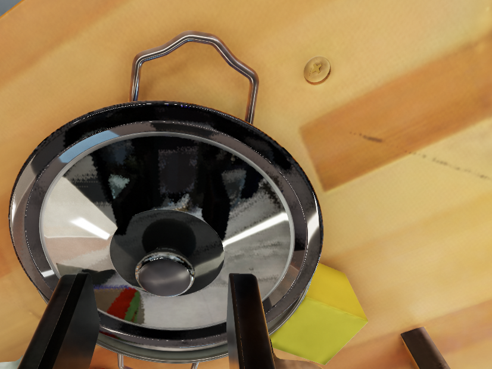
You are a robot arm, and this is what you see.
Q1. Gripper pointing at the small yellow block with under 3.2 centimeters of offset from its axis? Answer yes or no.
A1. no

Q2. Hey, is the spot at (436,104) within 20 centimeters of your fingertips right now? Answer yes or no.
A2. yes

Q3. pointing line of jaws within 2 centimeters of the spot at (217,308)
Answer yes or no.
A3. no

